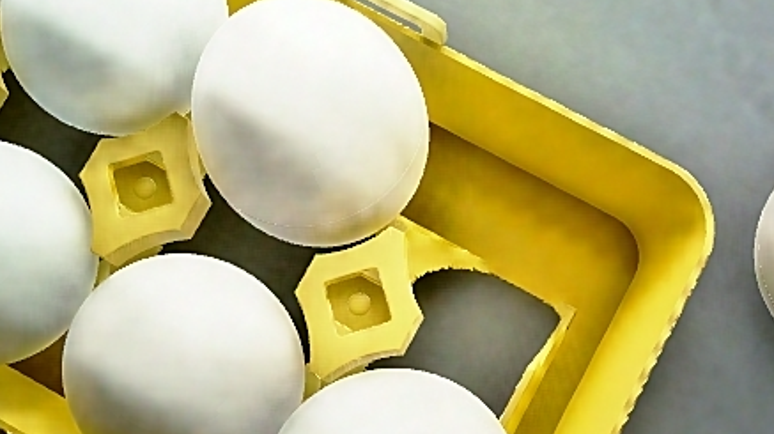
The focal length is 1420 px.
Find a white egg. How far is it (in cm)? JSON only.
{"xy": [282, 66], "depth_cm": 22.4}
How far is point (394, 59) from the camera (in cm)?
24.0
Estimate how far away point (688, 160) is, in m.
0.28
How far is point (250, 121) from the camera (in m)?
0.23
